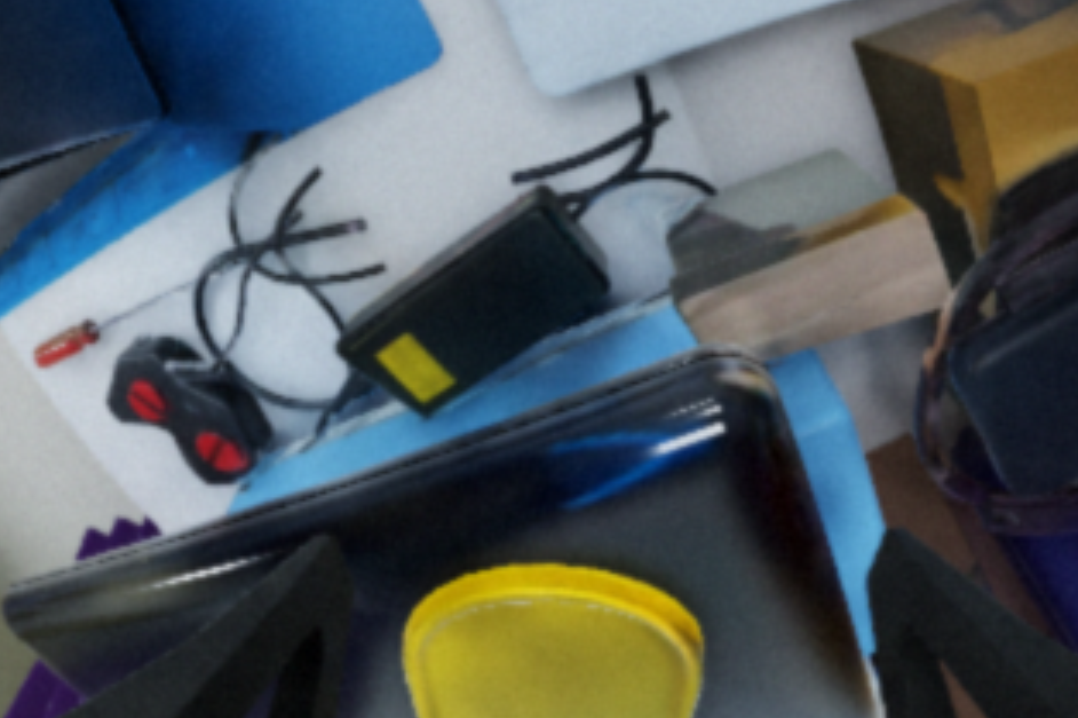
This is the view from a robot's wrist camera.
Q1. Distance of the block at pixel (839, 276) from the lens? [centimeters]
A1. Maybe 20.3 centimeters.

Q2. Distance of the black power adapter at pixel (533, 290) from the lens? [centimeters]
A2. Maybe 26.4 centimeters.

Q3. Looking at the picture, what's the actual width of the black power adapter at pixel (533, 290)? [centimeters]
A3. roughly 5.2 centimeters

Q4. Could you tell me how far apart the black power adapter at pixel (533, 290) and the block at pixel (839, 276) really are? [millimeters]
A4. My estimate is 117 millimeters.

